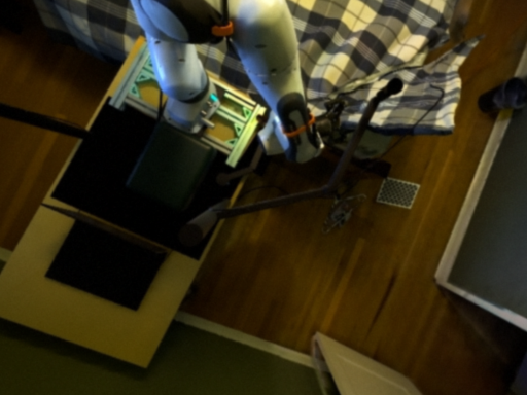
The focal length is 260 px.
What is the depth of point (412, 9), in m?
1.249
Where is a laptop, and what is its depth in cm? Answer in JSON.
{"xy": [111, 274], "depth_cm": 96.4}
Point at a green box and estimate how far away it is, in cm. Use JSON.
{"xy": [173, 176], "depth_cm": 89.9}
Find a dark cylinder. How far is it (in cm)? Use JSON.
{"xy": [492, 98], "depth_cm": 196.5}
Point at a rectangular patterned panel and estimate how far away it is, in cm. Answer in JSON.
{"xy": [391, 189], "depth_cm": 193.3}
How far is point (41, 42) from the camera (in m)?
1.546
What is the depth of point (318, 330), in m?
1.888
